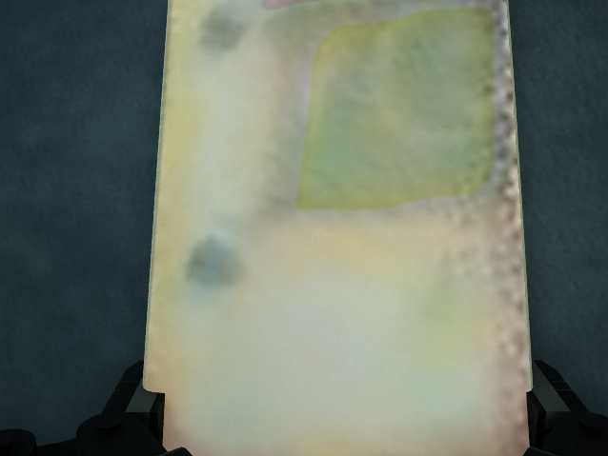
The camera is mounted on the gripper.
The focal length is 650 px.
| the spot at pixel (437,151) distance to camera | 15 cm |
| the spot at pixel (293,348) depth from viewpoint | 14 cm |
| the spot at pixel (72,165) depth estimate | 20 cm |
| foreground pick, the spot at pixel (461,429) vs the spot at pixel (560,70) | the spot at pixel (461,429) |
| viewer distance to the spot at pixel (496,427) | 14 cm |
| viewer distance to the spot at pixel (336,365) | 14 cm |
